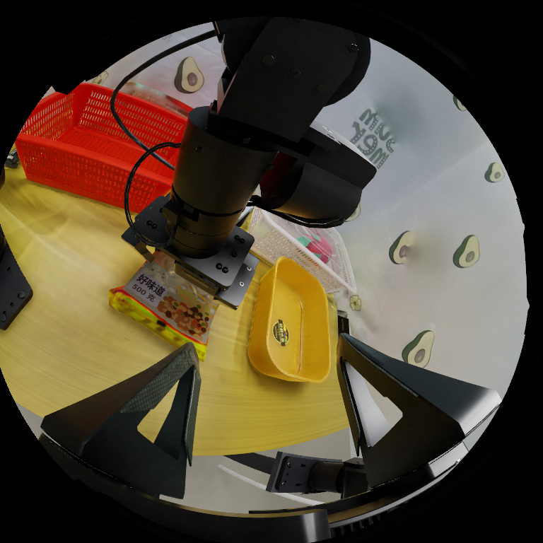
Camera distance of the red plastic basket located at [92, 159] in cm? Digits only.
13.1
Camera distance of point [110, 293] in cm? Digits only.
16.9
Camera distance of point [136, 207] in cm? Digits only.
25.0
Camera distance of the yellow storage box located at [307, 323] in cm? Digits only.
41.9
